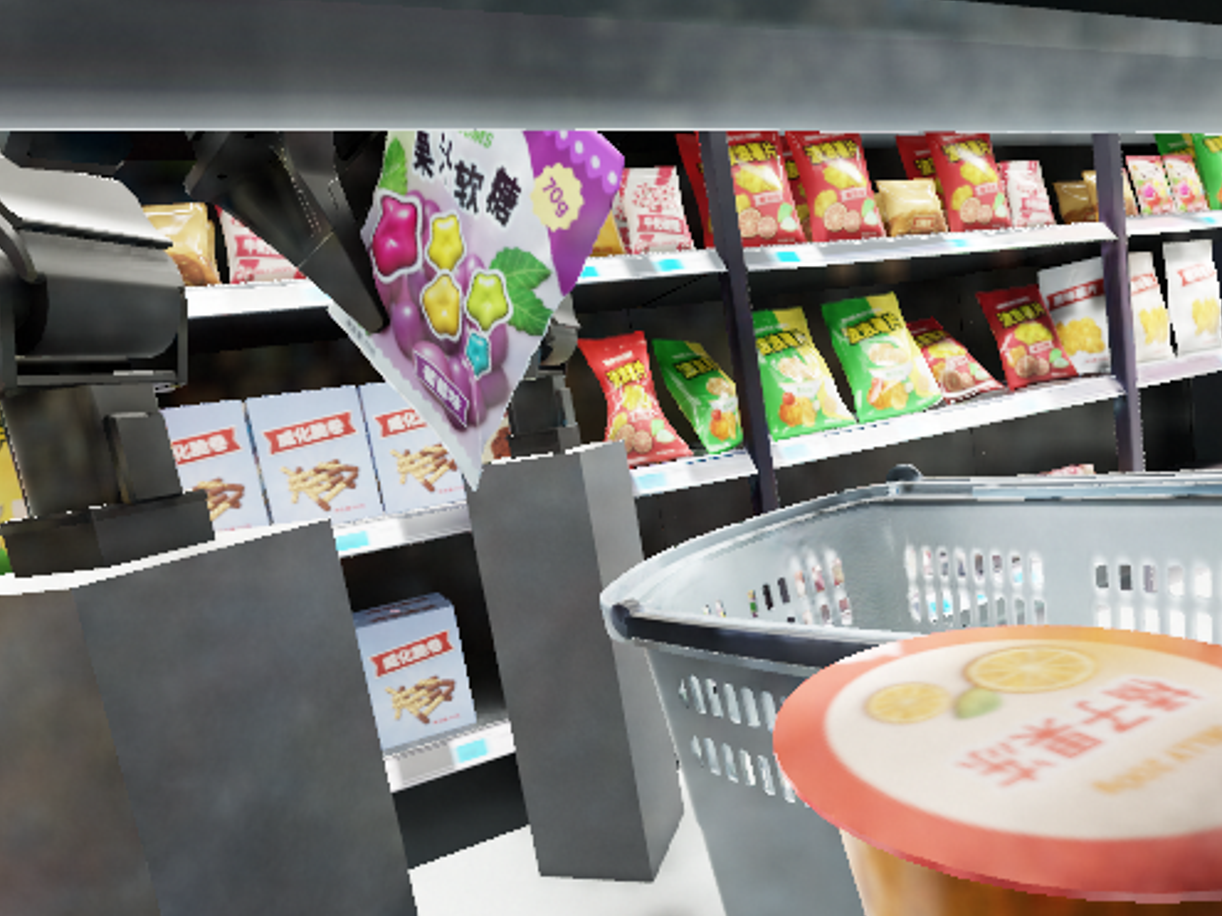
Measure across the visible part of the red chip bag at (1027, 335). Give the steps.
Actual size ≈ 20.9 cm
Endpoints: (1010, 286), (1044, 382)
Size in the image = sqrt((1044 - 1010)^2 + (382 - 286)^2) = 102 px
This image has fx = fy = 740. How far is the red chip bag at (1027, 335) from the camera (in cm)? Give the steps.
Depth = focal length * actual size / size in the image = 740 * 20.9 / 102 = 151.6 cm
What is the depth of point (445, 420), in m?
0.275
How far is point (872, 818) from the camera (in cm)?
10.5
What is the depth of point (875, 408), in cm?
117.7
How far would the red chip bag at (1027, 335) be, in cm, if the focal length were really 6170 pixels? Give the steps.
Depth = focal length * actual size / size in the image = 6170 * 20.9 / 102 = 1264.2 cm
